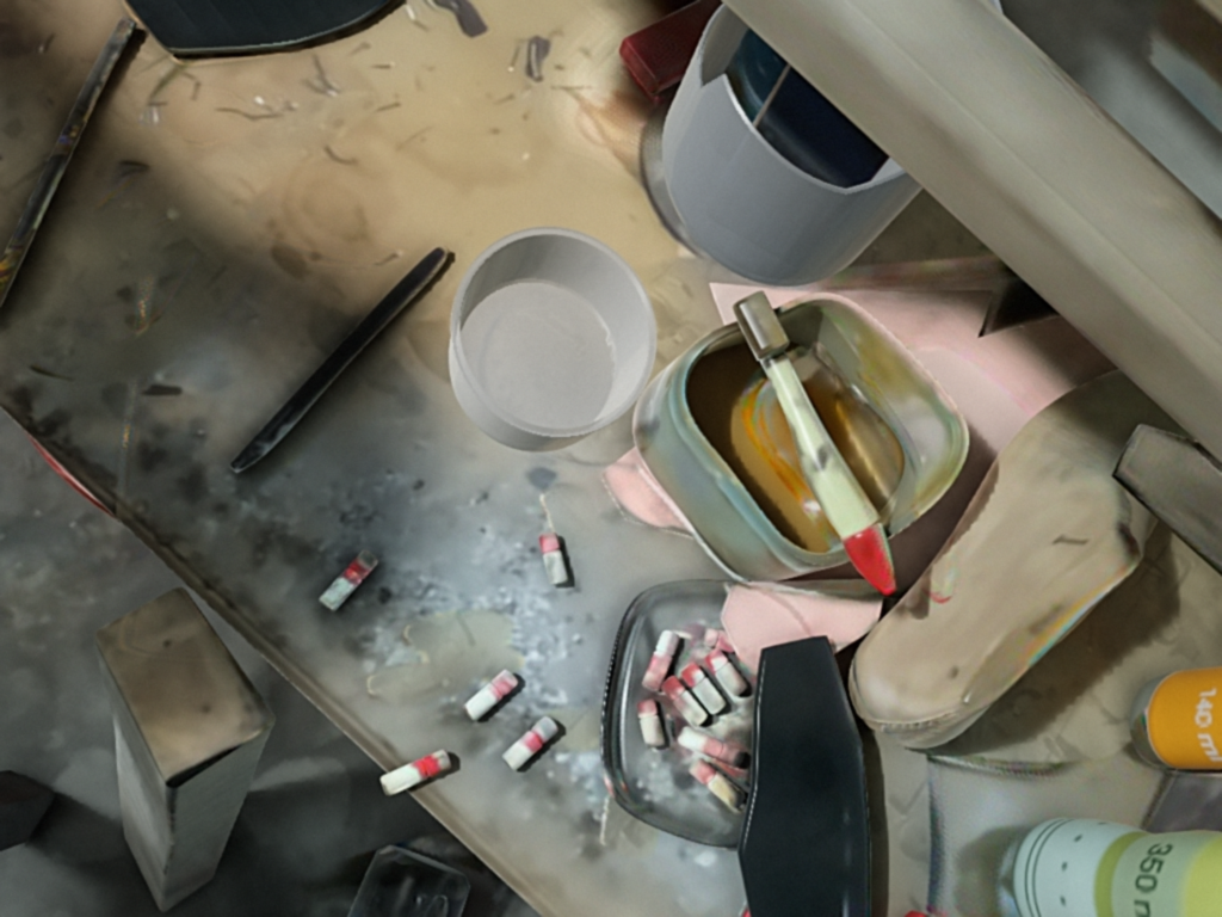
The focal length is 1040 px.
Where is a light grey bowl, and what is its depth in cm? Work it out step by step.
Location: (555, 346)
Edge pixels: (552, 226), (552, 451)
Apparent span = 451 − 226 = 225 px
True span ≈ 9.8 cm
Depth = focal length × true span ÷ apparent span = 1040 × 9.8 ÷ 225 = 45.3 cm
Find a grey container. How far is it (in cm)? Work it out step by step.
Location: (721, 164)
Edge pixels: (676, 92), (855, 257)
Apparent span = √((855 − 676)² + (257 − 92)²) = 243 px
True span ≈ 11.7 cm
Depth = focal length × true span ÷ apparent span = 1040 × 11.7 ÷ 243 = 50.1 cm
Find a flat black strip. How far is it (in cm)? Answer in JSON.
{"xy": [795, 806], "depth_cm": 44.1}
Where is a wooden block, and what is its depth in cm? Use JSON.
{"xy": [187, 789], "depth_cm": 43.2}
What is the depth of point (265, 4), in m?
0.494
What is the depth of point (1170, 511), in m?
0.294
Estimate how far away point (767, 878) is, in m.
0.432
